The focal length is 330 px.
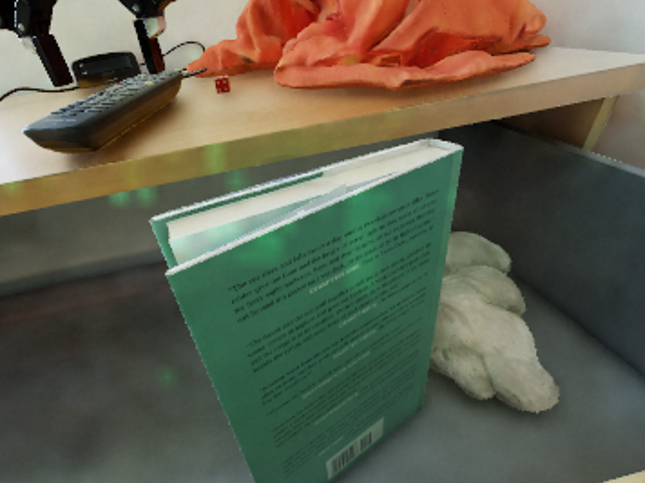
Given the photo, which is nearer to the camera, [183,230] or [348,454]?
[183,230]

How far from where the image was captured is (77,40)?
52.8 cm

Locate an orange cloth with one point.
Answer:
[430,24]

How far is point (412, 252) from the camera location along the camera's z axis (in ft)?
0.635

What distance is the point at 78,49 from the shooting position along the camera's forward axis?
21.06 inches

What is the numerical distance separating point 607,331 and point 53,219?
65.1 centimetres

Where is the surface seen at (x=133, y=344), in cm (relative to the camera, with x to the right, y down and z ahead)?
(-23.1, 12.7, 35.5)

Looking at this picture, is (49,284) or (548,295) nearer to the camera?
(548,295)

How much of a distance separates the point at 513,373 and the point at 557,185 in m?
0.205

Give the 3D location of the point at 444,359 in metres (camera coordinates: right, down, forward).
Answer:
(0.105, 0.109, 0.310)

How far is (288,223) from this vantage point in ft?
0.426

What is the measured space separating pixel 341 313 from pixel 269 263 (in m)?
0.062

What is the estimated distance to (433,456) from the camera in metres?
0.271

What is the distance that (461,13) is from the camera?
340 millimetres

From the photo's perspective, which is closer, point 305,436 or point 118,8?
point 305,436

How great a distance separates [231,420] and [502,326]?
0.242 meters

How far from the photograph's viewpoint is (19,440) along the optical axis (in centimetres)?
26.1

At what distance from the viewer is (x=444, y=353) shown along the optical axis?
31.0 centimetres

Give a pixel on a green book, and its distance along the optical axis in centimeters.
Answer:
(272,335), 14.7 centimeters
